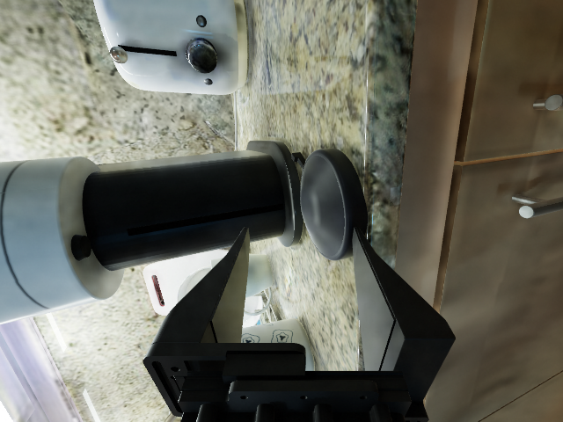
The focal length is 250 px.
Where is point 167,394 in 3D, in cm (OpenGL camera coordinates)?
(-4.8, -7.8, -11.0)

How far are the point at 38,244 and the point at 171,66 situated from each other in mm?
301

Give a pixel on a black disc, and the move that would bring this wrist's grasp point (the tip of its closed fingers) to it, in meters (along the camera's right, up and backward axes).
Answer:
[332,211], offset (0.022, 0.015, -0.003)

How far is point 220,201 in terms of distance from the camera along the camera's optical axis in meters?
0.262

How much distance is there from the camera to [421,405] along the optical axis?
11.8 cm

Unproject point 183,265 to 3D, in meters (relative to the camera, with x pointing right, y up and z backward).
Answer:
(-0.271, -0.154, -0.726)

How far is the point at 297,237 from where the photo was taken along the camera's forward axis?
0.959ft

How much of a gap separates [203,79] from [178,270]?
20.58 inches

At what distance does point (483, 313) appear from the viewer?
0.964 ft

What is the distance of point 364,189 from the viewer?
16.0 centimetres

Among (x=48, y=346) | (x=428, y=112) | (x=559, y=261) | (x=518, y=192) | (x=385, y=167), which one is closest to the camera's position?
(x=385, y=167)

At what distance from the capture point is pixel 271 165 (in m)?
0.287

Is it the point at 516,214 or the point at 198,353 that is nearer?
the point at 198,353

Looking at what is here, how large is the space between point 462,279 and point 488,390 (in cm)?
24.9

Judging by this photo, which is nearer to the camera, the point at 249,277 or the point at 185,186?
the point at 185,186

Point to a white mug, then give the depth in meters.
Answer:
[256,265], 0.506 meters

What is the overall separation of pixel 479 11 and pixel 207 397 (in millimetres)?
295

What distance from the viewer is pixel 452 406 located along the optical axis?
337 mm

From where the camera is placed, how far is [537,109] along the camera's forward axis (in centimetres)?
21.9
